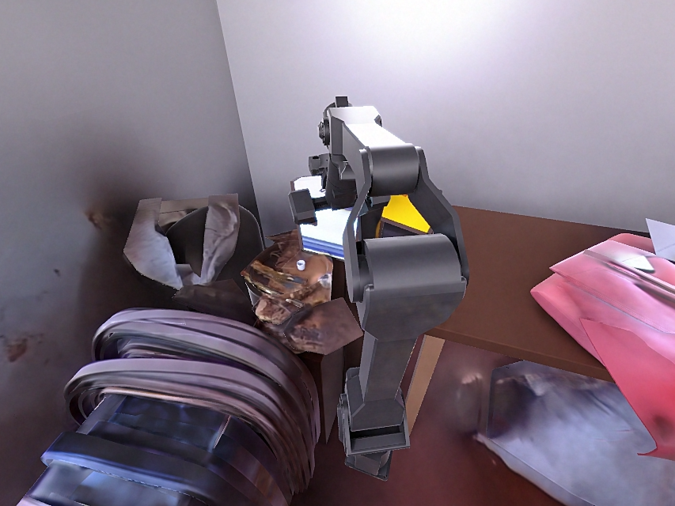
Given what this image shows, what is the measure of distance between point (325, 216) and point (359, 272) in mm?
558

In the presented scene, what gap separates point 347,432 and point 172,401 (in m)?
0.362

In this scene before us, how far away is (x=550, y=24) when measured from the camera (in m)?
1.233

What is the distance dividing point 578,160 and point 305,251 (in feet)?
5.305

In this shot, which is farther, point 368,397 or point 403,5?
point 403,5

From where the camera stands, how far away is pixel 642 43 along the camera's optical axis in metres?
1.232

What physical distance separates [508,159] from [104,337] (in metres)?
1.858

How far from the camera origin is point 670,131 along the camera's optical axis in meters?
1.411

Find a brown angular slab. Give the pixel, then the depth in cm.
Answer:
(318, 326), 65.9 cm

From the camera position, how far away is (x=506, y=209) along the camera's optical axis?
1.764 meters

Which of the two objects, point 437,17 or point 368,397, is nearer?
point 368,397

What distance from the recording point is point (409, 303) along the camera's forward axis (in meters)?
0.195

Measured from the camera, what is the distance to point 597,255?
69.4cm

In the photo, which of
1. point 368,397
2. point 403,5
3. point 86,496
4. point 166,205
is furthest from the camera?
point 403,5

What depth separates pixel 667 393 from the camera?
1.738 ft

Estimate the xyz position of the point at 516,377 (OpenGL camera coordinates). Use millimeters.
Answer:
(758, -528, -1235)

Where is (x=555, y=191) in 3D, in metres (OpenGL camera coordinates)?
(1.238, 0.349, -1.659)

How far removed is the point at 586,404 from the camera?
108.8cm
